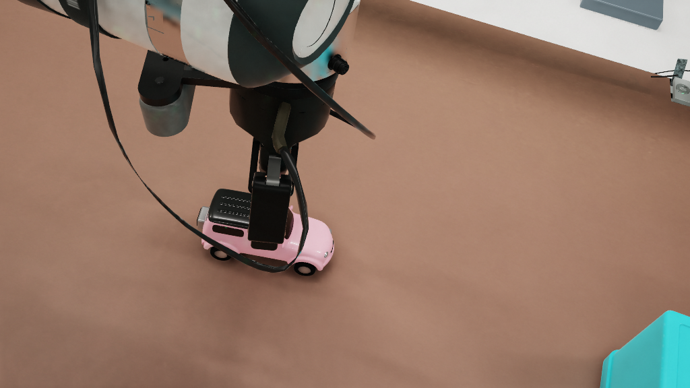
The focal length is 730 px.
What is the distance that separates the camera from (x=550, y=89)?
913mm

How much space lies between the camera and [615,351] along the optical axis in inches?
26.34

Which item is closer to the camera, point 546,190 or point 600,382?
point 600,382

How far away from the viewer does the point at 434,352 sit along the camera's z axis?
0.659m

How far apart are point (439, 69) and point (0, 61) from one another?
1.666 ft

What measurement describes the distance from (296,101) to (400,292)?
26.8 cm

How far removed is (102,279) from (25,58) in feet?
1.020

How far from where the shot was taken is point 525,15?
40.19 inches

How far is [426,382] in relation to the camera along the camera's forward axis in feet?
2.098

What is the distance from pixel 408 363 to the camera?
649mm

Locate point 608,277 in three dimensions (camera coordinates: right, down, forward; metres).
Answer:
(0.267, 0.084, 0.741)

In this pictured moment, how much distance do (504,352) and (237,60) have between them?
43.4cm

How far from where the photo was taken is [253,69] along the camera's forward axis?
350 millimetres

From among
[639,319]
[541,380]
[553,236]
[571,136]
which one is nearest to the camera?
[541,380]

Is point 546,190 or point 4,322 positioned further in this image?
point 546,190

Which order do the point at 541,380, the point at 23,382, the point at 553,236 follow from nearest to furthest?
the point at 23,382 < the point at 541,380 < the point at 553,236

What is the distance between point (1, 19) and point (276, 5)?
65.2 centimetres

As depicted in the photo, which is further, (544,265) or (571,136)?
(571,136)

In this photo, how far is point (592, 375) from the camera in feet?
2.189

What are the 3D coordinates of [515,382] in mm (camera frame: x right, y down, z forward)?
(152, 168, 652)

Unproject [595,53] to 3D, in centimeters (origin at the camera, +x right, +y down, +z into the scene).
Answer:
(33.8, -19.0, 98.9)

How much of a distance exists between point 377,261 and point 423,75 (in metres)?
0.287

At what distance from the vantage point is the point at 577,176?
2.705ft
